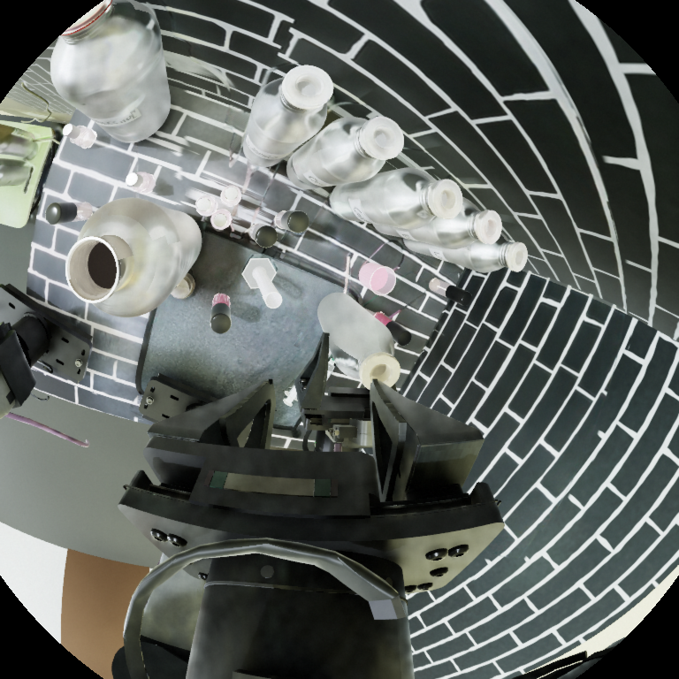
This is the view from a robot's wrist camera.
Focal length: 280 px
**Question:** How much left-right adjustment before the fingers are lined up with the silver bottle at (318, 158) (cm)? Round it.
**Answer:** Left by 1 cm

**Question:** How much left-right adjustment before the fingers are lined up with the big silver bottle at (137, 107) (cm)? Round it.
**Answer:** Left by 17 cm

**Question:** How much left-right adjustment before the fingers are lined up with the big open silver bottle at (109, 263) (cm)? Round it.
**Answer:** Left by 20 cm

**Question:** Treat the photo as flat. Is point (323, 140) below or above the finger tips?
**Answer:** Above

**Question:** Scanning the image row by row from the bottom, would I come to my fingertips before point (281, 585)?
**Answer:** No

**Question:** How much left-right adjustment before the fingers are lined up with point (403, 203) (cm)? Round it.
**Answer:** Right by 7 cm

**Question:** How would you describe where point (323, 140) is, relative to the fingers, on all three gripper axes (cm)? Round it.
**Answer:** Left by 0 cm; up by 15 cm; forward by 13 cm

